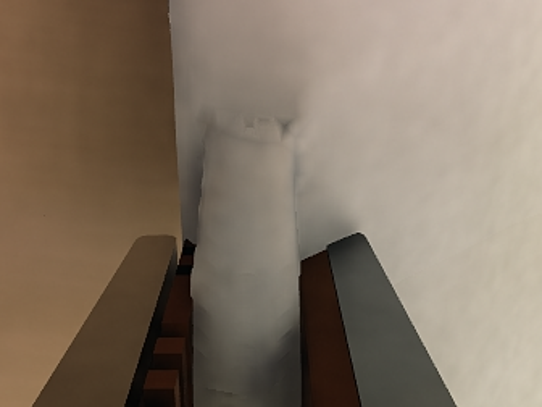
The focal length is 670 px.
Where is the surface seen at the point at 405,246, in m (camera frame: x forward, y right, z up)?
(0.075, 0.015, -0.005)

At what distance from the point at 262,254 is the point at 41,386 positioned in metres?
0.19

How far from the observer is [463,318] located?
0.09m

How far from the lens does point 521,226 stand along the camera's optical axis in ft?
0.29

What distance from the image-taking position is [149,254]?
6.4cm

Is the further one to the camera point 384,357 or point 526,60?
point 526,60

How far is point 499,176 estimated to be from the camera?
8.1cm

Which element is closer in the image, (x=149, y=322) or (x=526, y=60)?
(x=149, y=322)

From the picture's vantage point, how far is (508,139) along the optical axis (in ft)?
0.26

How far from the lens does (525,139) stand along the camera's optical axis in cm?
8.1

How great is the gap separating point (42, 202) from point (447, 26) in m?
0.16

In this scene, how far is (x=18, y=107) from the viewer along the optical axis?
0.19 m

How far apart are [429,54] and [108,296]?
37 millimetres

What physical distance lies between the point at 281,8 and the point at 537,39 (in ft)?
0.11

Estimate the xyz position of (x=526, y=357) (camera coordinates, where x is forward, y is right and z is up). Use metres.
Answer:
(0.100, 0.037, -0.022)

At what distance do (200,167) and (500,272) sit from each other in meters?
0.05

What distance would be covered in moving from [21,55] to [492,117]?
0.15 meters

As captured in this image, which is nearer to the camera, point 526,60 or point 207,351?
point 207,351

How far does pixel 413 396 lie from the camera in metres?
0.04

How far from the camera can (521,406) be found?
4.05 inches

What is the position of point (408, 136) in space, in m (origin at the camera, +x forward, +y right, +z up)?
(0.067, 0.014, 0.007)
